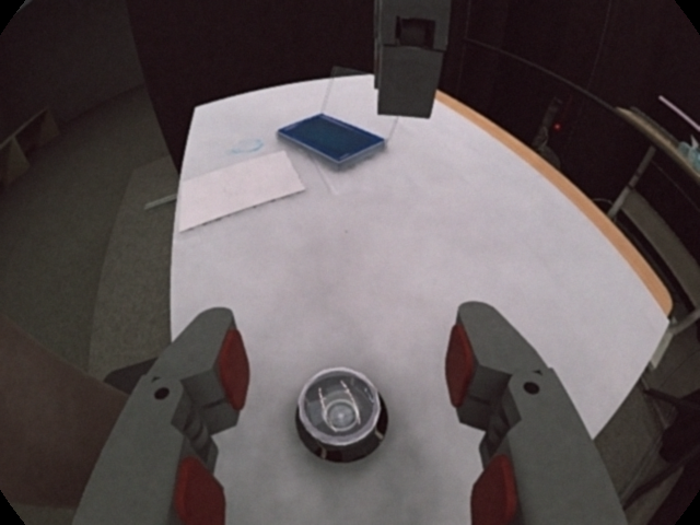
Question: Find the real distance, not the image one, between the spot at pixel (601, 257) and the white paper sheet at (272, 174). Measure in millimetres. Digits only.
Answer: 410

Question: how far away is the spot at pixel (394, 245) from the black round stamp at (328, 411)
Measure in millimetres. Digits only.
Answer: 178

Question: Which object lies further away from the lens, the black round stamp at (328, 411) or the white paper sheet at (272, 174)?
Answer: white paper sheet

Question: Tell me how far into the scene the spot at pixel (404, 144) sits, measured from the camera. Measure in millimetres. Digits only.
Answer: 377

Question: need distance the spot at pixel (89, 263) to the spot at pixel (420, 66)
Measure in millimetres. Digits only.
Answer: 1602

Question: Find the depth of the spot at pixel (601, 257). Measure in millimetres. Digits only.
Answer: 249

